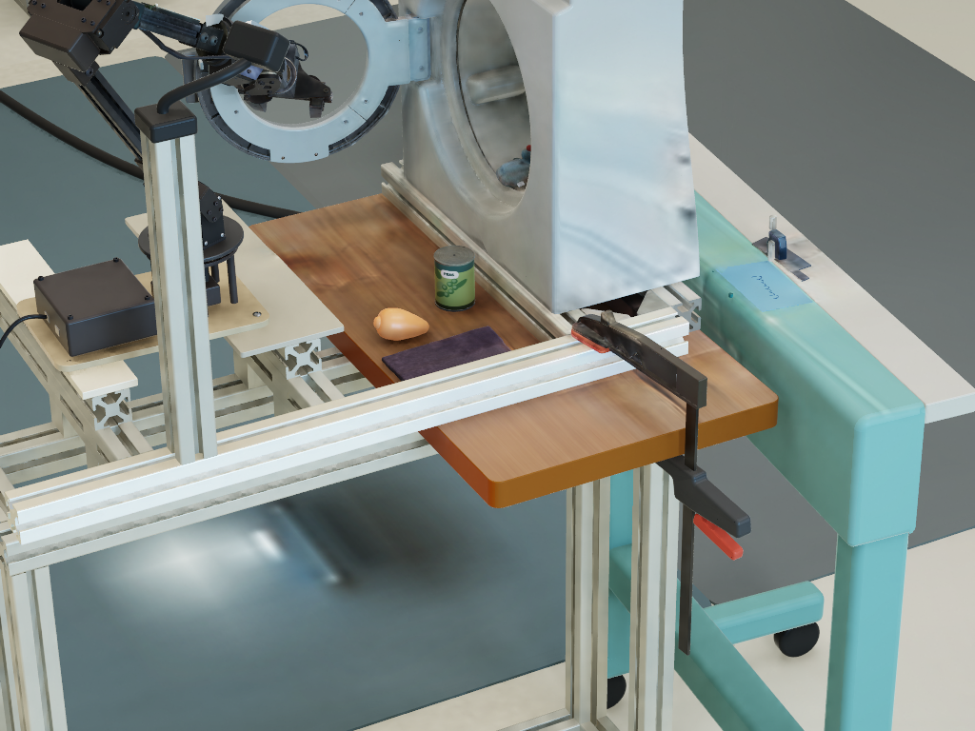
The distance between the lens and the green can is 2.8 metres.
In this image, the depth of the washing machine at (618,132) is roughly 2.7 metres.
